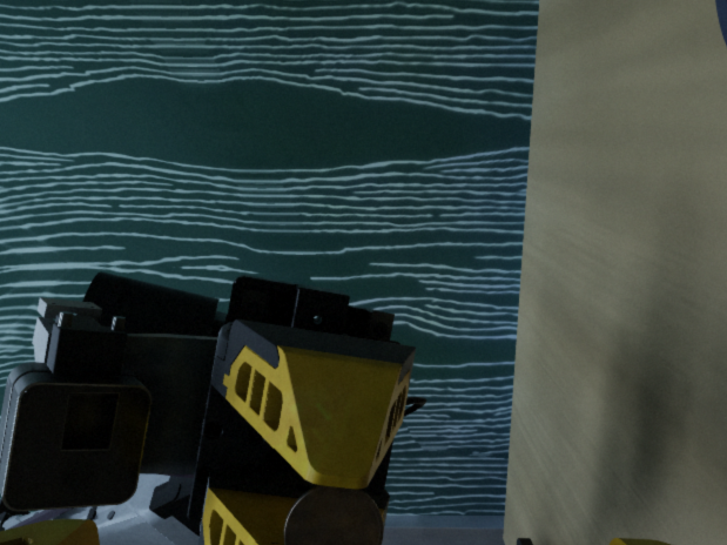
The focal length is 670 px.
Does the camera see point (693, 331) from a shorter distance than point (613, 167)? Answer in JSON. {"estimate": true}
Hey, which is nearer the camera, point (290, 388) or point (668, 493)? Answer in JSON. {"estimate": "point (290, 388)"}
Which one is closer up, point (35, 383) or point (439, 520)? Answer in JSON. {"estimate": "point (35, 383)"}
